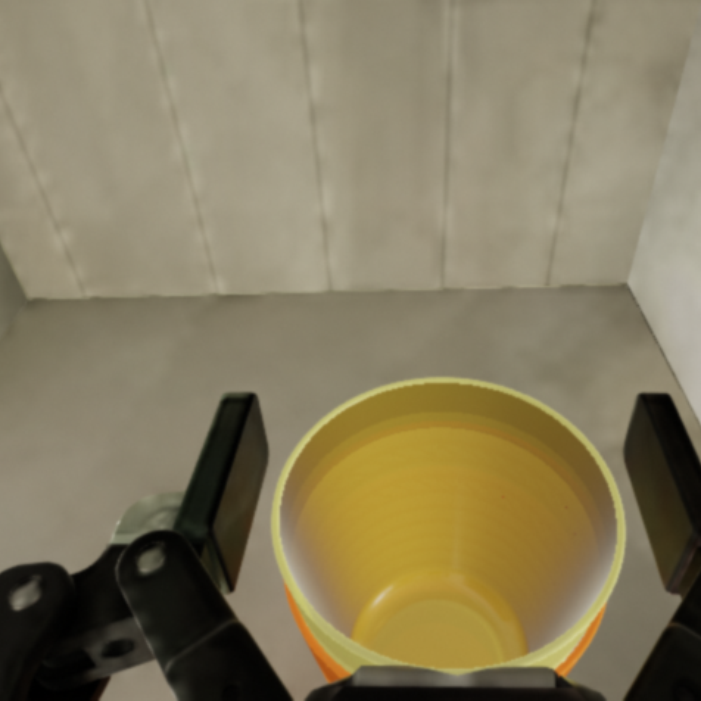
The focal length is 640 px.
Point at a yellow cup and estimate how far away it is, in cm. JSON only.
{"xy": [370, 516], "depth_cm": 18.6}
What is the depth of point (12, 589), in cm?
10.1
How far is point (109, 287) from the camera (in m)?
0.360
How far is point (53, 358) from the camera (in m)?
0.324
